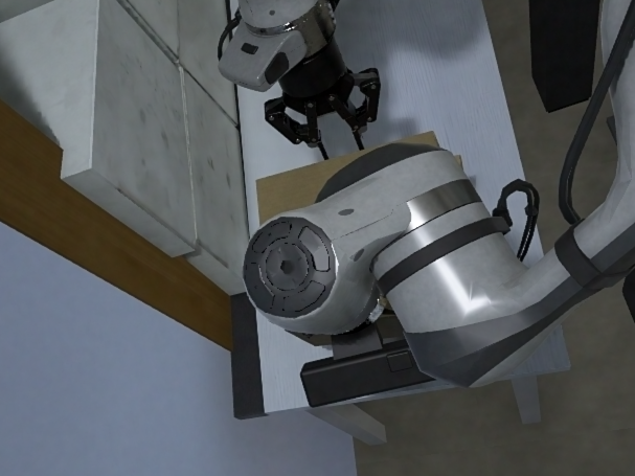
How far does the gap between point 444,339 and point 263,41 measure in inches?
14.99

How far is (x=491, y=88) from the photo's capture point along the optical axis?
115.0cm

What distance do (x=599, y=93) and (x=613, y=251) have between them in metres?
0.093

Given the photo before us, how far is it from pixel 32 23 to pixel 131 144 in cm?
19.6

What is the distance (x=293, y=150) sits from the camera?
1207 mm

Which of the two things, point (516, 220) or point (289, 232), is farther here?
point (516, 220)

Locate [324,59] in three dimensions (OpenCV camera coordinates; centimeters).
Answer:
(0.8, -18.6, 76.8)

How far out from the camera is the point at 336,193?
0.531 metres

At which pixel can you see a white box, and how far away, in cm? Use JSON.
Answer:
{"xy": [103, 129], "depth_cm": 77.8}

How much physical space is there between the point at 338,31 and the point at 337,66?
514mm

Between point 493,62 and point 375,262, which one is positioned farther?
point 493,62

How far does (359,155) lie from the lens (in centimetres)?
87.2

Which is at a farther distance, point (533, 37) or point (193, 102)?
point (533, 37)

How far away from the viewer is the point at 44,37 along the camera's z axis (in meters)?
0.850

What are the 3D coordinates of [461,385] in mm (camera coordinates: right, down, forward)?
(100, 102, 514)

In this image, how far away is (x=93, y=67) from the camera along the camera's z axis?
798 mm

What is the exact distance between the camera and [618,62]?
389mm

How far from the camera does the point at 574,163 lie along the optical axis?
1.407 ft
